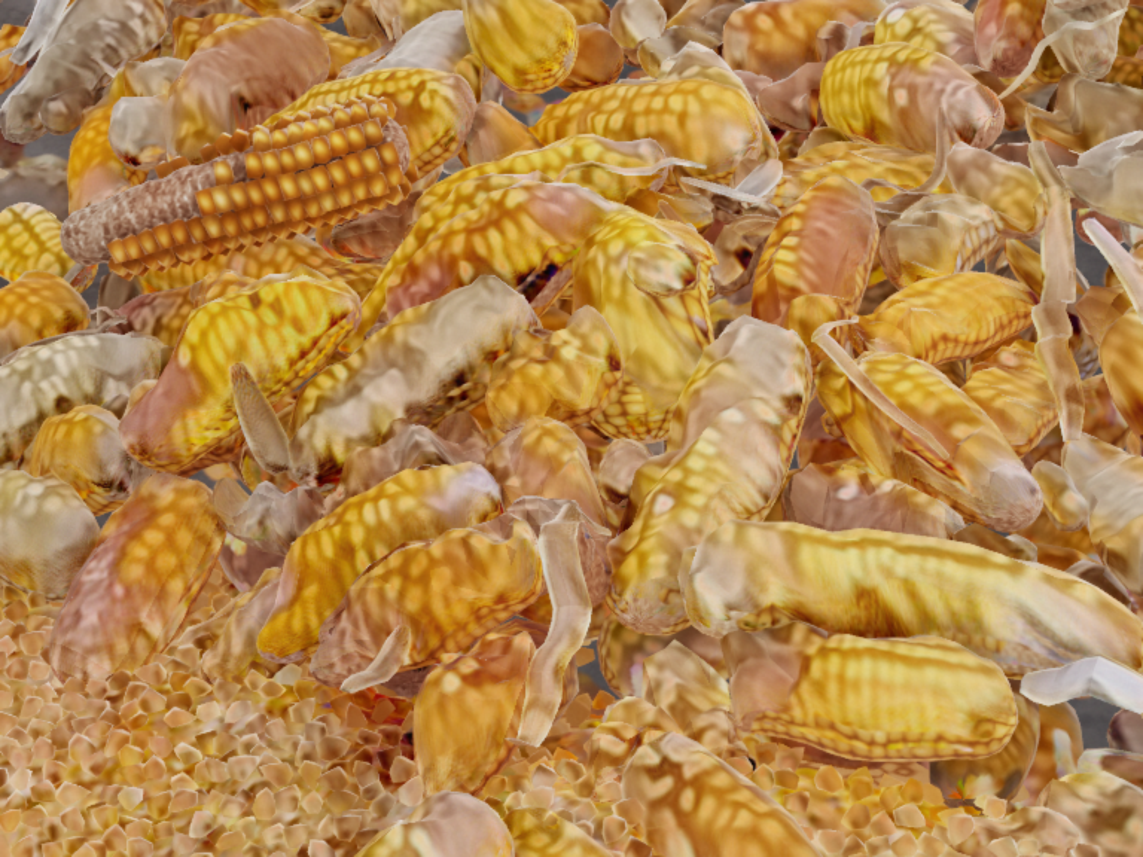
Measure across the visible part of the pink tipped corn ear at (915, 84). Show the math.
Real size ≈ 3.3 cm
Edge pixels: (904, 148), (922, 47)
Apparent size = √((922 − 904)² + (148 − 47)²) = 103 px
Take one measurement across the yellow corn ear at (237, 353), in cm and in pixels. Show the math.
Real size ≈ 8.0 cm
Edge pixels: (120, 440), (336, 281)
Apparent size = √((336 − 120)² + (440 − 281)²) = 268 px
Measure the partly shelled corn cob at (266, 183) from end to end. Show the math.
Real size ≈ 11.8 cm
Edge pixels: (61, 244), (411, 141)
Apparent size = √((411 − 61)² + (244 − 141)²) = 365 px
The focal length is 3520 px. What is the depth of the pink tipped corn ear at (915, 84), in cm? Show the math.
Distance from the camera = focal length × real size ÷ apparent size = 3520 × 3.3 ÷ 103 = 112.8 cm
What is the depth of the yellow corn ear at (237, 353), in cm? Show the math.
Distance from the camera = focal length × real size ÷ apparent size = 3520 × 8.0 ÷ 268 = 105.1 cm
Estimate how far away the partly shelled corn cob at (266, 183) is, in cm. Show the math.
Distance from the camera = focal length × real size ÷ apparent size = 3520 × 11.8 ÷ 365 = 113.8 cm
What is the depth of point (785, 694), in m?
0.938
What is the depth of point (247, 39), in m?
1.183
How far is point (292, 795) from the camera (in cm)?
95.7
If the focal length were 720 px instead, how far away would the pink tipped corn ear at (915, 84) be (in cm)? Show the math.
Distance from the camera = focal length × real size ÷ apparent size = 720 × 3.3 ÷ 103 = 23.1 cm
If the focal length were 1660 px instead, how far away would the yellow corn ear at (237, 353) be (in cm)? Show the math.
Distance from the camera = focal length × real size ÷ apparent size = 1660 × 8.0 ÷ 268 = 49.6 cm
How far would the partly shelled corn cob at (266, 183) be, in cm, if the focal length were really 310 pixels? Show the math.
Distance from the camera = focal length × real size ÷ apparent size = 310 × 11.8 ÷ 365 = 10.0 cm
